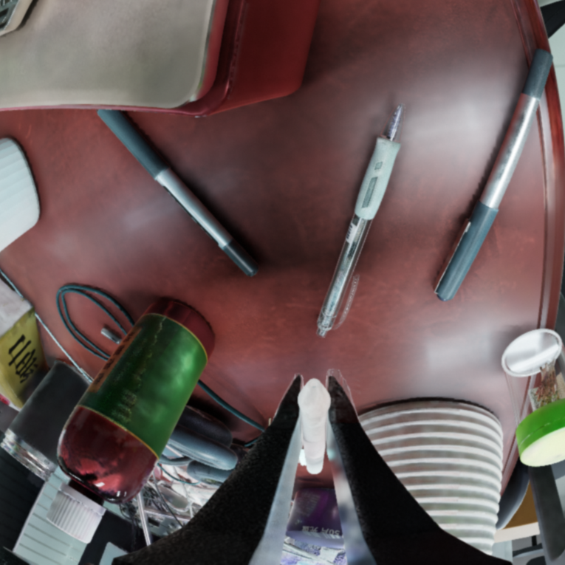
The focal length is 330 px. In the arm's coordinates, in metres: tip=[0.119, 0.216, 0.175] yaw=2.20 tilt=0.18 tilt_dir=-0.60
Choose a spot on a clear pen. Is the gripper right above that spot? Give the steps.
Clear pen: pixel (384, 163)
Where the gripper would land: (340, 265)
Offset right in the image: about 0.017 m
Offset up in the image: about 0.056 m
Image right, in the arm's axes = (cos(yaw), sin(yaw)) = (cos(2.20), sin(2.20)) = (-0.589, 0.808)
Image up, in the arm's axes = (-sin(yaw), cos(yaw)) = (-0.808, -0.589)
Move = offset right * image right + offset up * image up = 0.017 * (-0.589, 0.808) + 0.056 * (-0.808, -0.589) = (-0.055, -0.019) m
Goal = tip + move = (0.119, 0.216) + (-0.055, -0.019) = (0.064, 0.197) m
Length of the move = sqrt((-0.055)^2 + (-0.019)^2) = 0.058 m
Lined up (within 0.02 m)? 0.058 >= 0.02, so no
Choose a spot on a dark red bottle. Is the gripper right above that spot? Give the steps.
Dark red bottle: pixel (162, 340)
Where the gripper would land: (340, 265)
Offset right in the image: about -0.106 m
Offset up in the image: about -0.049 m
Image right, in the arm's axes = (cos(yaw), sin(yaw)) = (cos(2.20), sin(2.20)) = (-0.589, 0.808)
Image up, in the arm's axes = (-sin(yaw), cos(yaw)) = (-0.808, -0.589)
Move = offset right * image right + offset up * image up = -0.106 * (-0.589, 0.808) + (-0.049) * (-0.808, -0.589) = (0.102, -0.057) m
Goal = tip + move = (0.119, 0.216) + (0.102, -0.057) = (0.221, 0.159) m
Length of the move = sqrt(0.102^2 + (-0.057)^2) = 0.117 m
Lined up (within 0.02 m)? 0.117 >= 0.02, so no
